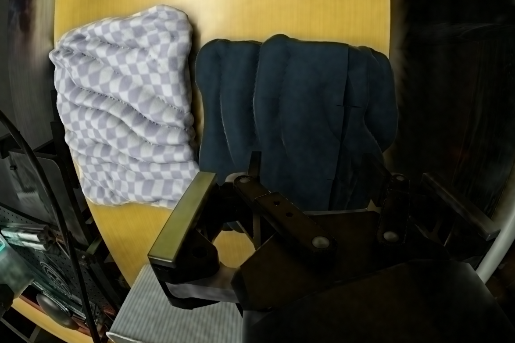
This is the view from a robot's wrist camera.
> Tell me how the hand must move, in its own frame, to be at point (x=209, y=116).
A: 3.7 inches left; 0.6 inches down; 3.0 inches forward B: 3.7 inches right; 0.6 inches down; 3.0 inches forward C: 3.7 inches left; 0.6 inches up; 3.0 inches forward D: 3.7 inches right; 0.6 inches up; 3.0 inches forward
C
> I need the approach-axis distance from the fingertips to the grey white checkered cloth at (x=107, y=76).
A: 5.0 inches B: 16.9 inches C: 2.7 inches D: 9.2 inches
C
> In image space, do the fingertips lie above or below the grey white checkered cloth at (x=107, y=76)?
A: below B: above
A
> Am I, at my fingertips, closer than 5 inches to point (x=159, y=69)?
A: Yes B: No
B
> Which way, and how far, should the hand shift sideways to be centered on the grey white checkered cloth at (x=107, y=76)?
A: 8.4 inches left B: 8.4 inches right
A
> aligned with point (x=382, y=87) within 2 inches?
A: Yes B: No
B
